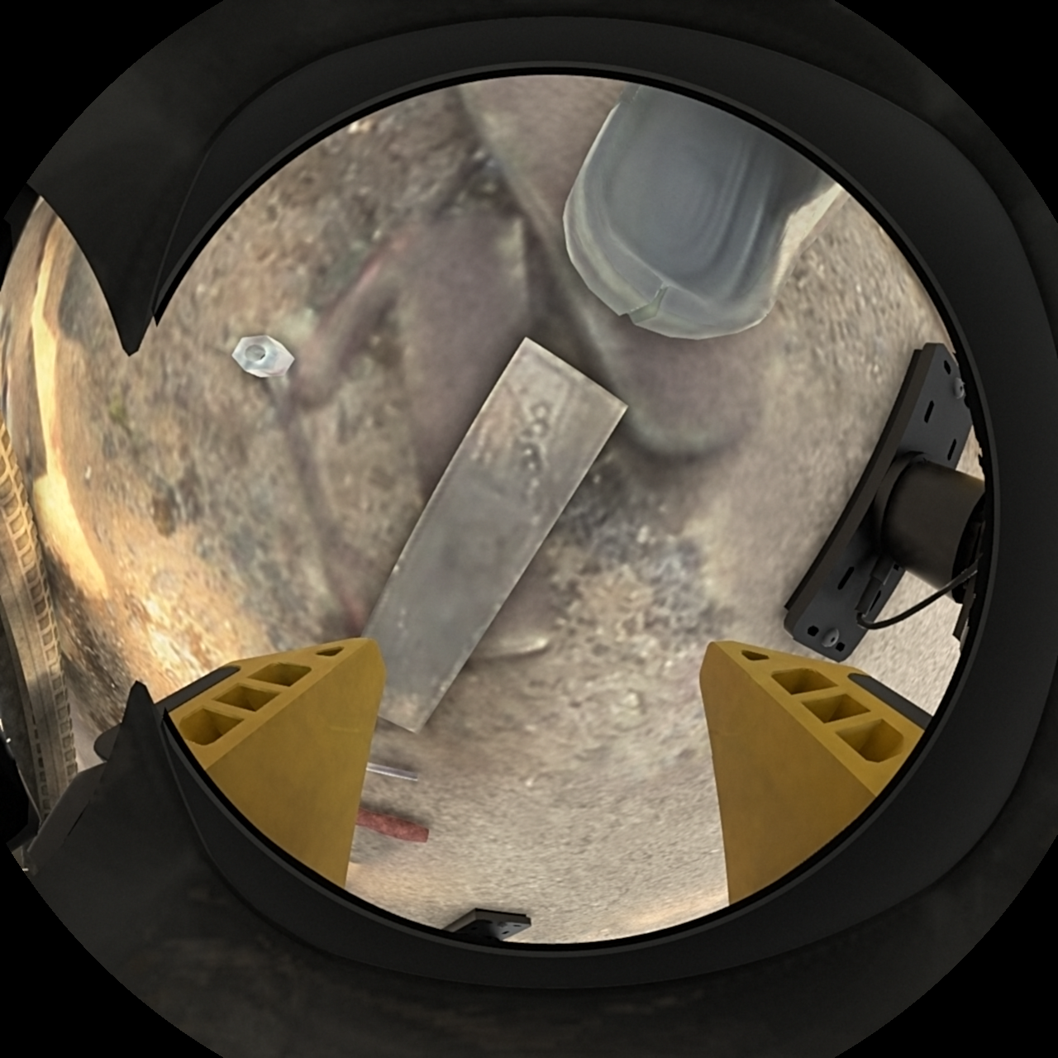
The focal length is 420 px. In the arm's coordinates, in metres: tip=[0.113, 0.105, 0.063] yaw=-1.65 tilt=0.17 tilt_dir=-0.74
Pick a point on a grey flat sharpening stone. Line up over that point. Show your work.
Grey flat sharpening stone: pixel (478, 503)
Spot straight below the gripper: (523, 543)
Offset right in the picture ≈ -0.016 m
Offset up in the picture ≈ 0.018 m
Picture right, in the arm's axes = (cos(yaw), sin(yaw)) = (cos(-1.65), sin(-1.65)) = (-0.079, -0.997)
Picture up, in the arm's axes = (-sin(yaw), cos(yaw)) = (0.997, -0.079)
Move = offset right · picture right + offset up · picture up = -0.016 · (-0.079, -0.997) + 0.018 · (0.997, -0.079) = (0.019, 0.015) m
Goal = tip + move = (0.113, 0.105) + (0.019, 0.015) = (0.132, 0.120) m
Distance to move = √(0.019² + 0.015²) = 0.024 m
Lined up to begin with (within 0.02 m)? 0.024 ≥ 0.02, so no
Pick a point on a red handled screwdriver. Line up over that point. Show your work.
Red handled screwdriver: pixel (409, 827)
Spot straight below the gripper: (523, 543)
Offset right in the picture ≈ -0.089 m
Offset up in the picture ≈ -0.222 m
Picture right, in the arm's axes = (cos(yaw), sin(yaw)) = (cos(-1.65), sin(-1.65)) = (-0.079, -0.997)
Picture up, in the arm's axes = (-sin(yaw), cos(yaw)) = (0.997, -0.079)
Move = offset right · picture right + offset up · picture up = -0.089 · (-0.079, -0.997) + (-0.222) · (0.997, -0.079) = (-0.214, 0.106) m
Goal = tip + move = (0.113, 0.105) + (-0.214, 0.106) = (-0.101, 0.211) m
Distance to move = √((-0.214)² + 0.106²) = 0.239 m
Lined up to begin with (within 0.02 m)? 0.239 ≥ 0.02, so no
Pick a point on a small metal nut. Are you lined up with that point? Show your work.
Small metal nut: pixel (257, 366)
Spot straight below the gripper: (523, 543)
Offset right in the picture ≈ -0.107 m
Offset up in the picture ≈ 0.081 m
Picture right, in the arm's axes = (cos(yaw), sin(yaw)) = (cos(-1.65), sin(-1.65)) = (-0.079, -0.997)
Picture up, in the arm's axes = (-sin(yaw), cos(yaw)) = (0.997, -0.079)
Move = offset right · picture right + offset up · picture up = -0.107 · (-0.079, -0.997) + 0.081 · (0.997, -0.079) = (0.089, 0.100) m
Goal = tip + move = (0.113, 0.105) + (0.089, 0.100) = (0.202, 0.205) m
Distance to move = √(0.089² + 0.100²) = 0.134 m
Lined up (within 0.02 m)? 0.134 ≥ 0.02, so no
